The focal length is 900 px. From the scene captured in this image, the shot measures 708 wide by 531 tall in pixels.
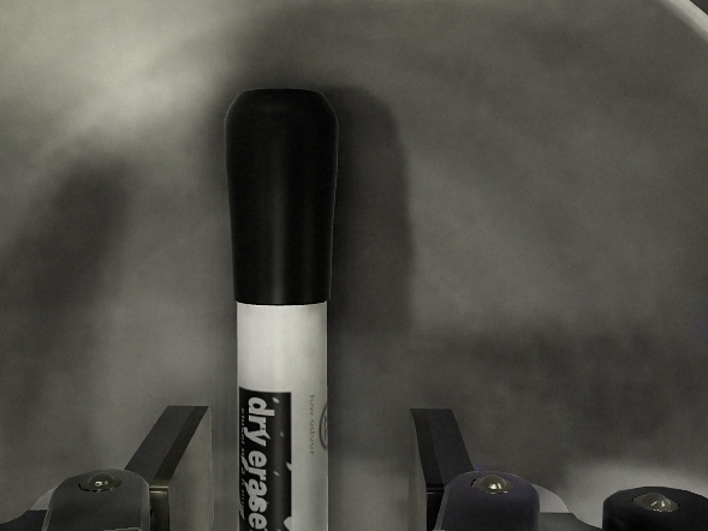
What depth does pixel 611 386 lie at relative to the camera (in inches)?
6.52

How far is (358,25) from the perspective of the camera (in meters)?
0.14

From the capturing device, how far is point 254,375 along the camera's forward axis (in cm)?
14.7

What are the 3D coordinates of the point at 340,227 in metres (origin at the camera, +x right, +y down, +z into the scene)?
(-0.002, -0.007, 0.167)

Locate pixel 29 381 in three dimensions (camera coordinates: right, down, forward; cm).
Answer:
(-6.1, 2.2, 16.9)

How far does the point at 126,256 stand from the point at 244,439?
1.67 inches

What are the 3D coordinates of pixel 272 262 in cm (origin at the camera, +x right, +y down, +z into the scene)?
(-1.3, 0.0, 14.4)

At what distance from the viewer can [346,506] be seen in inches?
6.89

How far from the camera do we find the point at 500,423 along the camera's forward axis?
173 millimetres

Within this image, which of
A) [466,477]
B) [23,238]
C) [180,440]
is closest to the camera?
[466,477]

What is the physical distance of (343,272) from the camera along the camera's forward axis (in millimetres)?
168

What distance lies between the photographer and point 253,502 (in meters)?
0.15

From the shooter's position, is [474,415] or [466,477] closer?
[466,477]

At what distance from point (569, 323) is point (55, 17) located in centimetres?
10.2

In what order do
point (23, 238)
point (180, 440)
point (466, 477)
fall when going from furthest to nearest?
point (23, 238), point (180, 440), point (466, 477)

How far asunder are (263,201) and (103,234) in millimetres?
39

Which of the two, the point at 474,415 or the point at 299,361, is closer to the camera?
the point at 299,361

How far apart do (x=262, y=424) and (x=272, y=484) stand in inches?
0.39

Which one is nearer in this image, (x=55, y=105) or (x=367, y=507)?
(x=55, y=105)

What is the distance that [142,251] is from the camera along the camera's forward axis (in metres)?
0.17

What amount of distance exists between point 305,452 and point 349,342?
2.8 centimetres

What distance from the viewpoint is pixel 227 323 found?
0.17 m

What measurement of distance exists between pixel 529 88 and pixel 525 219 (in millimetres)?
27
